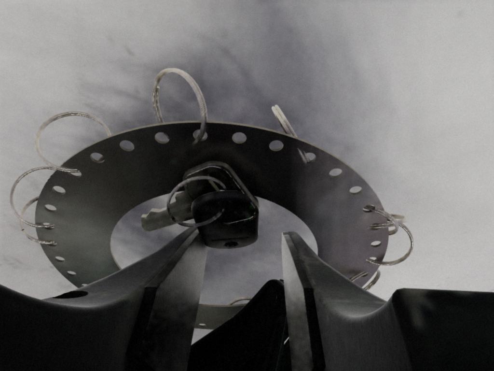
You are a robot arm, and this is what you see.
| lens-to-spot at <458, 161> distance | 20 cm |
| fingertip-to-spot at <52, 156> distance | 10 cm |
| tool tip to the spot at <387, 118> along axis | 6 cm |
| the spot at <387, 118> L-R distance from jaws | Right 7 cm |
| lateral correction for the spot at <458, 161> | Right |
